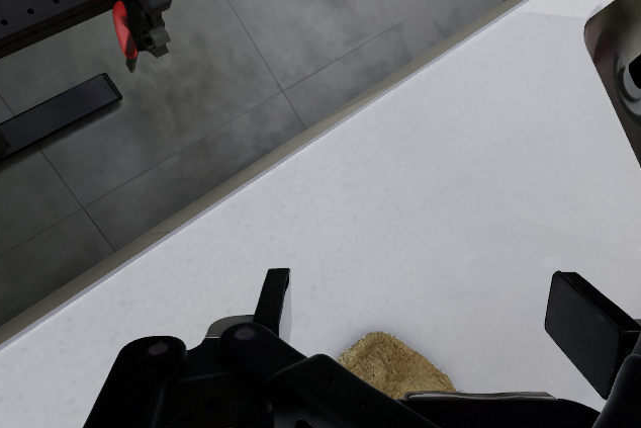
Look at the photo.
Give the sideways, vertical and forward/back distances from the fingertips to the surface at (522, 297).
Roughly 0.189 metres right, 0.178 metres down and 0.325 metres forward.
From the wrist camera, does the surface at (197, 224) show up left or right of the gripper?
Should be left.
How far apart are the jaw tips and the surface at (317, 229)?
0.270 metres.
What forward advance puts the fingertips level with the surface at (197, 224)?
The surface at (197, 224): 0.218 metres.
